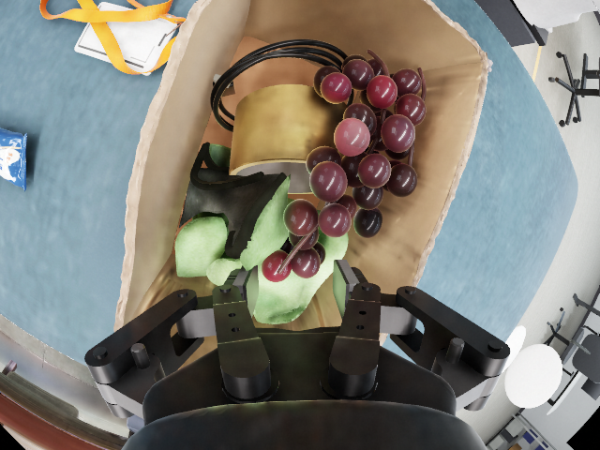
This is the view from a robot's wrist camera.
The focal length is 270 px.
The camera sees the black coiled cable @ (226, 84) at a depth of 15 cm.
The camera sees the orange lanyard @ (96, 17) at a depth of 15 cm.
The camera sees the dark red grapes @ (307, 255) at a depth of 16 cm.
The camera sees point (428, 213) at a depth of 13 cm.
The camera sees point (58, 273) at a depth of 22 cm.
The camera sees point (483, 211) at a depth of 34 cm.
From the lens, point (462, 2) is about 24 cm away.
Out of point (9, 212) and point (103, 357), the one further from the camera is point (9, 212).
